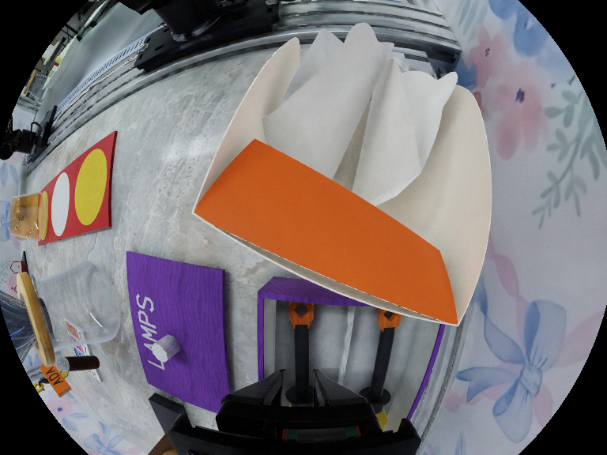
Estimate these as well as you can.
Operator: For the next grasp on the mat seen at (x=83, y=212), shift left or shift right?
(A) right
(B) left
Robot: B
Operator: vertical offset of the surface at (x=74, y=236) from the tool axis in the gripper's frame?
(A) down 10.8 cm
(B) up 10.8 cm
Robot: B
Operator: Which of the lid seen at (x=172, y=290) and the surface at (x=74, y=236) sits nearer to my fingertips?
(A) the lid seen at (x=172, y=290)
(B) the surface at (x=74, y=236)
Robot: A
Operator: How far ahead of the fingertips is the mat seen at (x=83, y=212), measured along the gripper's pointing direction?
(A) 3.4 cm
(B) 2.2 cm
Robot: A
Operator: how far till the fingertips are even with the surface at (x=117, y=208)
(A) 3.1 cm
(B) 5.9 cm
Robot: A
